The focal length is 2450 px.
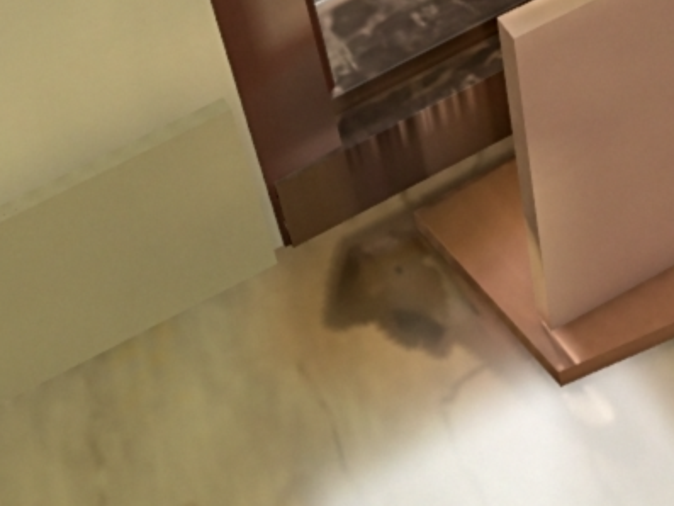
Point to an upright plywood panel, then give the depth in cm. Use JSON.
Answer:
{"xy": [584, 240], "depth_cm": 155.8}

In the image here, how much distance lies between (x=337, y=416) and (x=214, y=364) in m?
0.10

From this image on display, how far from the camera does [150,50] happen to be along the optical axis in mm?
1520

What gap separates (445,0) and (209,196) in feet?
0.75

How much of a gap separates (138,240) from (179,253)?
0.130 ft

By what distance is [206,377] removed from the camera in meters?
1.66

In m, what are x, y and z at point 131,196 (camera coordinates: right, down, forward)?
(-0.132, -0.037, 1.589)

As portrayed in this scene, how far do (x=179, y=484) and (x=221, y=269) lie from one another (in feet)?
0.52

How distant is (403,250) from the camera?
1.70m

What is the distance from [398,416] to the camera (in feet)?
5.31

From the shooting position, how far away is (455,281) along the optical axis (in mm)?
1677

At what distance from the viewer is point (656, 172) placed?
1542 mm

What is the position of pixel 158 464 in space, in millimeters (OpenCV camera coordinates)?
(-117, 139, 1628)

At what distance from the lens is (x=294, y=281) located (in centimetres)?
169.8

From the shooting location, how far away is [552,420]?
1.60 meters
